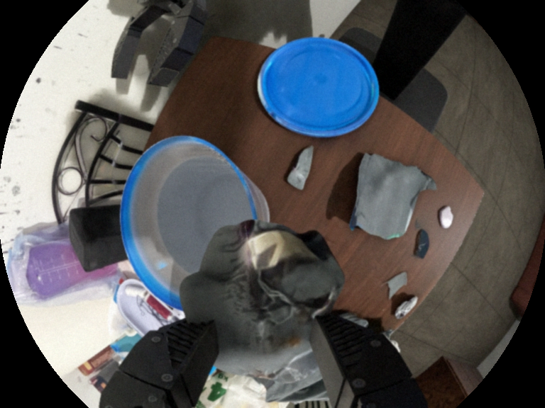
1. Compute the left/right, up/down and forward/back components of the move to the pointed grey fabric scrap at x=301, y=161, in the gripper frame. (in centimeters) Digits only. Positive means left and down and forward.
[-4.5, -15.5, 13.6]
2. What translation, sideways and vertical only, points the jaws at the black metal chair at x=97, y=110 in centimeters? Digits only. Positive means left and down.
[31.1, -25.8]
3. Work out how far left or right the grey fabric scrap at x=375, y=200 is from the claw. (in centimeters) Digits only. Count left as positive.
-14.3
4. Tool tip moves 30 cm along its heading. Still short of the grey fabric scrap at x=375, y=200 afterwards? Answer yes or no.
no
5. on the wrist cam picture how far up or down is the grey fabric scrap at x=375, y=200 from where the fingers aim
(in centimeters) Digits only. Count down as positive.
-9.6
